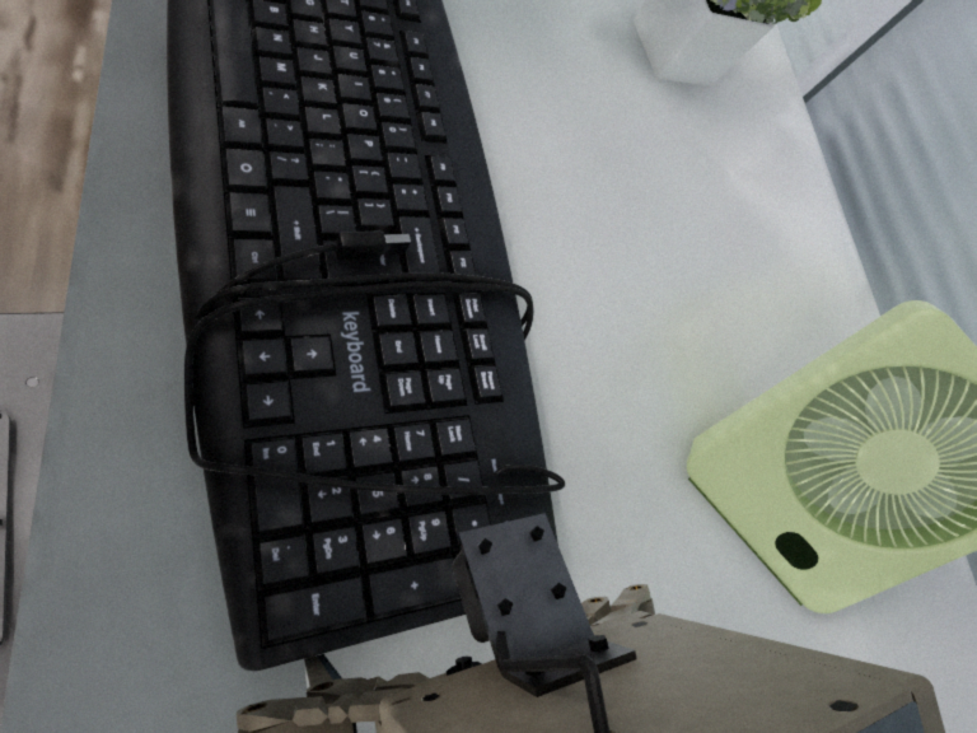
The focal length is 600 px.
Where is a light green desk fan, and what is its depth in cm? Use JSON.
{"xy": [897, 443], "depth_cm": 33.5}
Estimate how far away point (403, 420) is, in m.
0.26
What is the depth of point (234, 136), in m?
0.28
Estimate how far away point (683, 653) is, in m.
0.14
